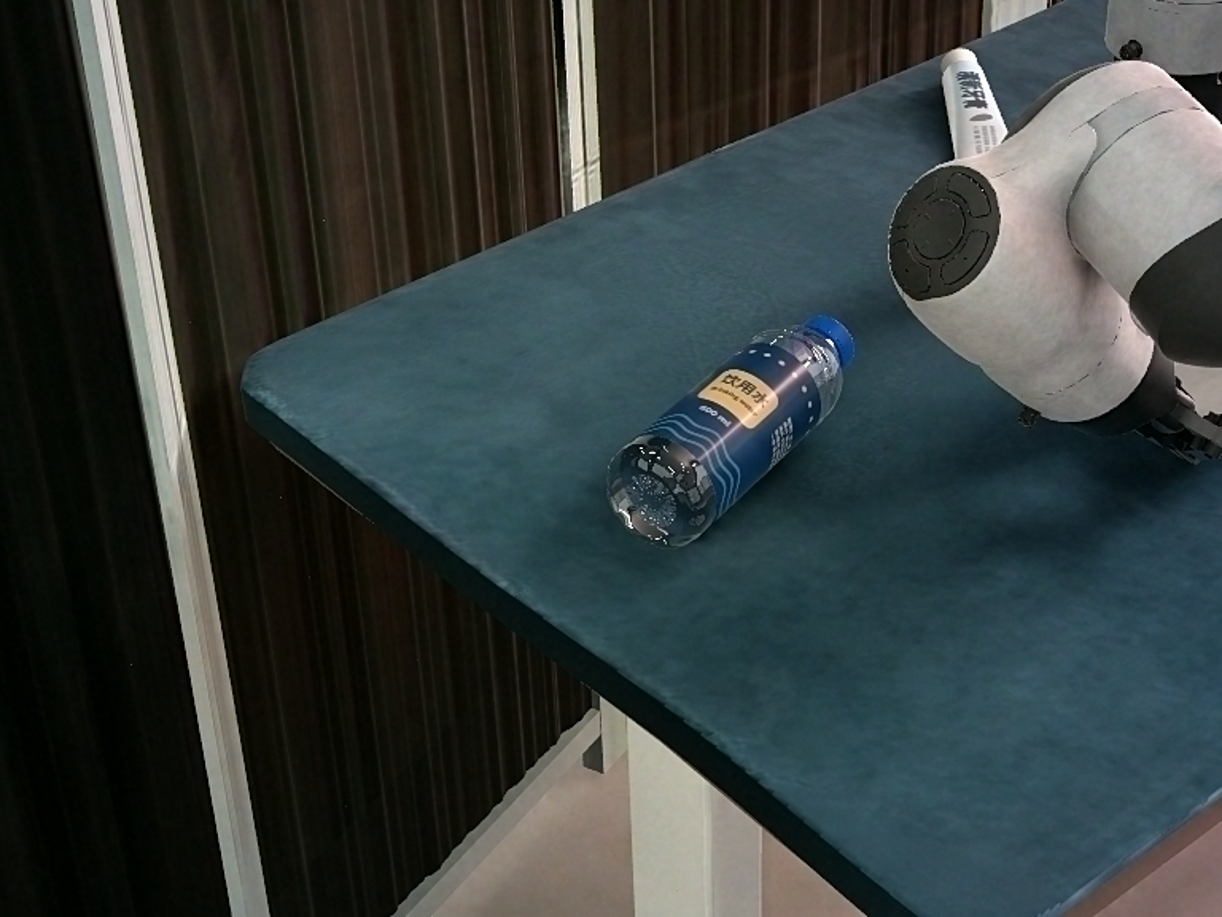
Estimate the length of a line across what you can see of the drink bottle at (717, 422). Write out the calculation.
Physical span ≈ 6.8 cm
Edges: (689, 392), (764, 474)
Span in pixels = sqrt((764 - 689)^2 + (474 - 392)^2) = 111 px
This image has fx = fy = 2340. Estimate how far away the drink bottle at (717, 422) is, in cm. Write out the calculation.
Distance = focal length * physical span / span in pixels = 2340 * 6.8 / 111 = 143.4 cm
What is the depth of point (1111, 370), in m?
1.264
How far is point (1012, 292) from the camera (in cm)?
117.9
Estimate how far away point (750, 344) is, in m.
1.468
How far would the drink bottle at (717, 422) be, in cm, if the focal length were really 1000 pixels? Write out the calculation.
Distance = focal length * physical span / span in pixels = 1000 * 6.8 / 111 = 61.3 cm
